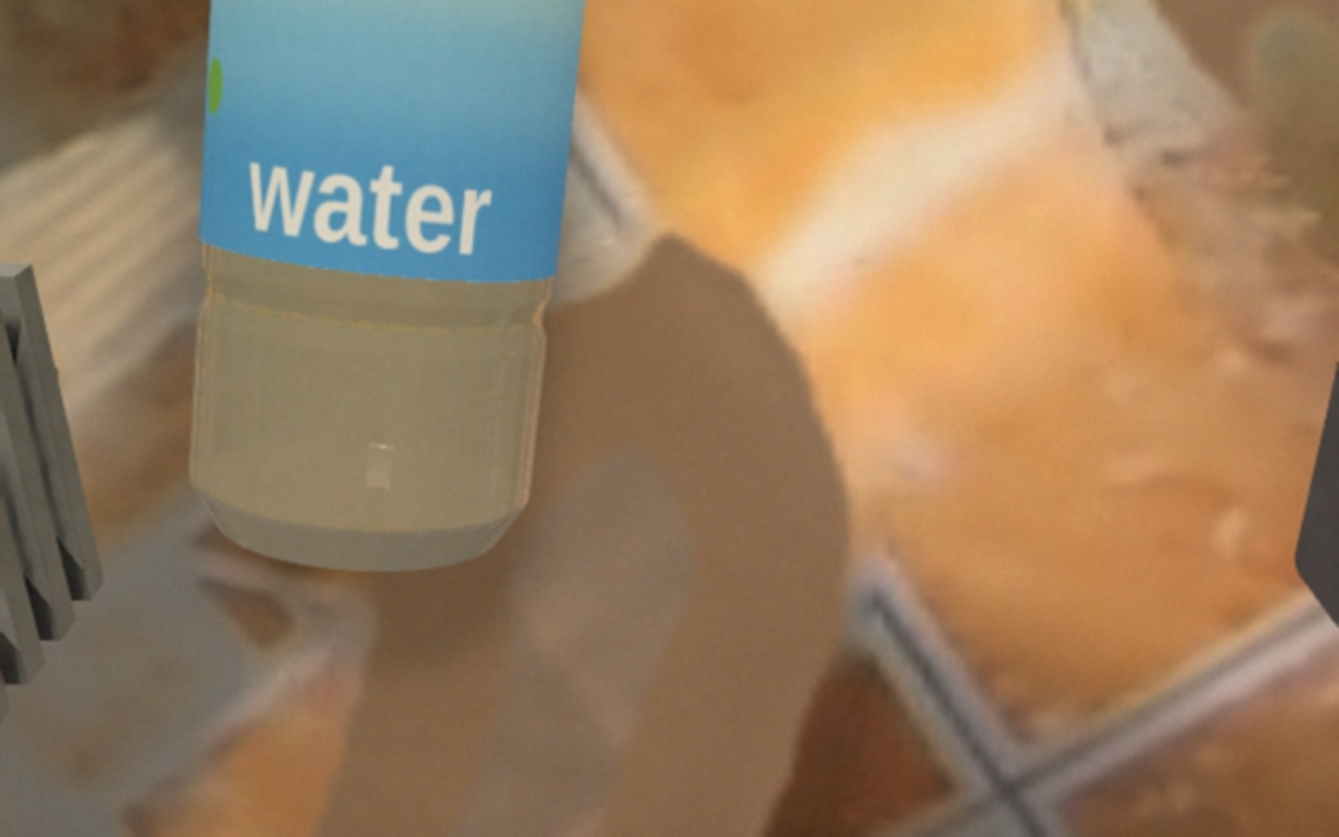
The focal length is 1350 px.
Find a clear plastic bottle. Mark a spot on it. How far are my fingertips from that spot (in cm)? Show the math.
Where the fingertips would meet: at (689, 426), depth ≈ 7.6 cm
Clear plastic bottle: at (329, 342), depth ≈ 20.2 cm
Forward = object depth − fingertip depth = 20.2 − 7.6 = 12.6 cm
Right of the fingertips ≈ -5.2 cm
Down from the fingertips ≈ -1.2 cm
Straight-line distance = √(forward² + right² + down²) = √(12.6² + (-5.2)² + (-1.2)²) = 13.7 cm
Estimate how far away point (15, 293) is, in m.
0.071
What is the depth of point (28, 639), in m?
0.072
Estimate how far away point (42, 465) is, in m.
0.074
